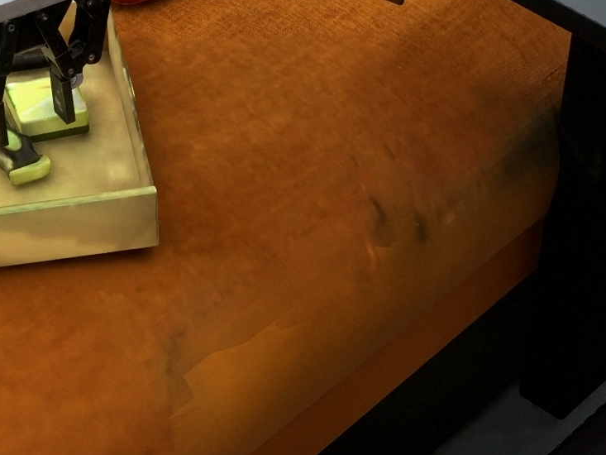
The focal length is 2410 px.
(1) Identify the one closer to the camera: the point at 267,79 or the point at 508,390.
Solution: The point at 267,79 is closer.
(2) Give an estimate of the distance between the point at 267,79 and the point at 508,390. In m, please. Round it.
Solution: Looks like 0.4 meters.
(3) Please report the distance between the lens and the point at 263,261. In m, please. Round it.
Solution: Looks like 1.8 meters.
